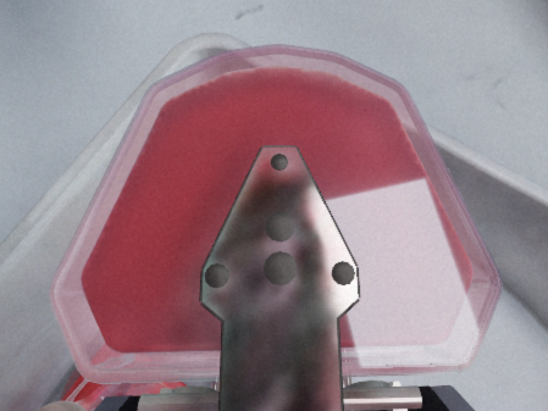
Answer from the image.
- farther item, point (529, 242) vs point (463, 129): point (463, 129)
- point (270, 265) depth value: 6.3 centimeters
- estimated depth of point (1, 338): 18.8 centimeters
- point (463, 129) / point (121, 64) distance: 28.5 centimeters
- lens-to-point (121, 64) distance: 31.0 centimeters
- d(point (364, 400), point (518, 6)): 38.7 centimeters
